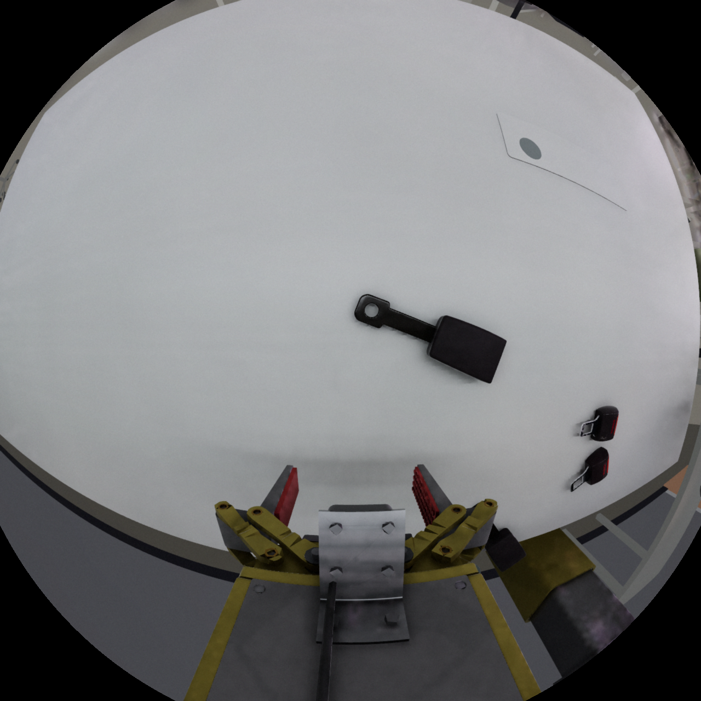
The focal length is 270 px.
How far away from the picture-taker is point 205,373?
28.2 cm

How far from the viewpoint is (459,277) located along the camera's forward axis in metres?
0.272

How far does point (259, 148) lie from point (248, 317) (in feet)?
0.713

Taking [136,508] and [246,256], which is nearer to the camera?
[246,256]

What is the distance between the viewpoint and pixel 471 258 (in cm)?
27.0

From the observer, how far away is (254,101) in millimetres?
249

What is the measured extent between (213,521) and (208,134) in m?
0.549

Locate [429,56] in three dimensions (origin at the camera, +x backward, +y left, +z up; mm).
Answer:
(-237, -130, 482)

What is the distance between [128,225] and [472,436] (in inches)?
21.33

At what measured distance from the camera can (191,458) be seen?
0.957ft

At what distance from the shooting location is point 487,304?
0.275 metres

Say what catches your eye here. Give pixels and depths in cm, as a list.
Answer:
- short buckle extender [610, 417]: 25.9 cm
- black seat belt buckle [455, 335]: 25.0 cm

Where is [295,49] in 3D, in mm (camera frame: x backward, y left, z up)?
(-236, 91, 497)

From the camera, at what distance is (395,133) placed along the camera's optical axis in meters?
0.256

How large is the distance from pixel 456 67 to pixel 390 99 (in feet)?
0.570

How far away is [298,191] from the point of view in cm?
26.4
